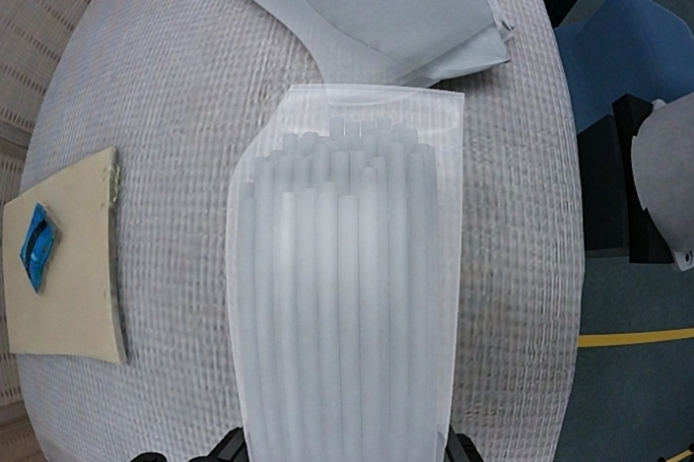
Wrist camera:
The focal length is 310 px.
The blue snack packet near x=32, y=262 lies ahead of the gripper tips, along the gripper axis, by 0.08 m.
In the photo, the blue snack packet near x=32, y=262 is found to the left of the gripper.
